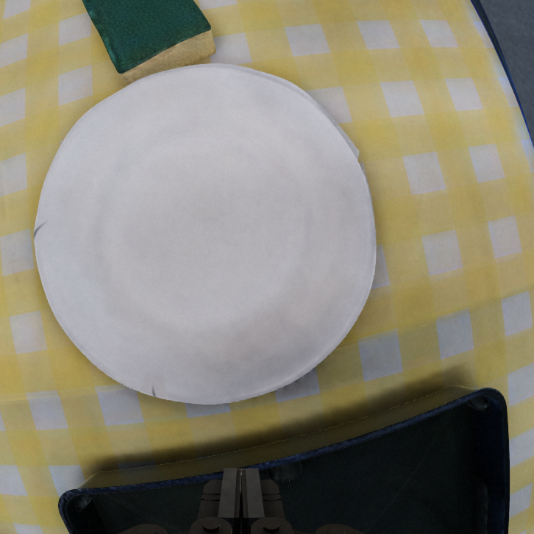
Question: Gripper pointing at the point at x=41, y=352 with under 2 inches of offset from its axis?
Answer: Nope

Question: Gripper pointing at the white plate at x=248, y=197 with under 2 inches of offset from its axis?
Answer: Nope

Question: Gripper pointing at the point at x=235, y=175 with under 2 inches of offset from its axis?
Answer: Nope

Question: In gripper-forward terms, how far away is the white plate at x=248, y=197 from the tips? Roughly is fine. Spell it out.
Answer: Three inches

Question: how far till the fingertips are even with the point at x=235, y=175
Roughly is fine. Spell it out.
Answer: Three inches

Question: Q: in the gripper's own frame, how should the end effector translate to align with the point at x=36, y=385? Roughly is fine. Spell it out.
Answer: Five inches left and zero inches up

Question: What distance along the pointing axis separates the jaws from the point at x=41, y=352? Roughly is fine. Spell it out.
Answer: Four inches

